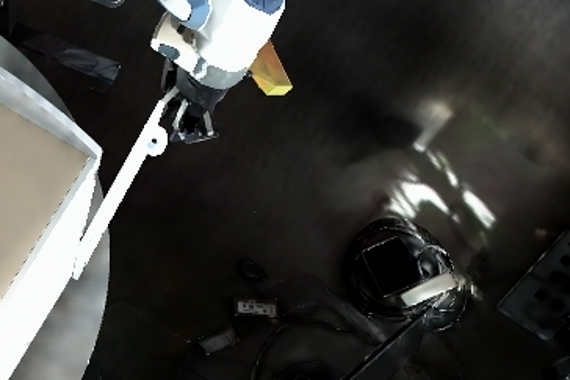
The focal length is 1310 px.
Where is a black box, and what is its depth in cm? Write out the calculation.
Pixel: (400, 271)
Opposite edges: (381, 242), (401, 289)
Span in the image = √((401 − 381)² + (289 − 242)²) = 51 px
Physical span ≈ 11.9 cm
Depth = focal length × physical span ÷ span in the image = 1310 × 11.9 ÷ 51 = 305.7 cm
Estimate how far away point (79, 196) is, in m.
1.50
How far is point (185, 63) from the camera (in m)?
1.71
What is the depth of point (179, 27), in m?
1.71
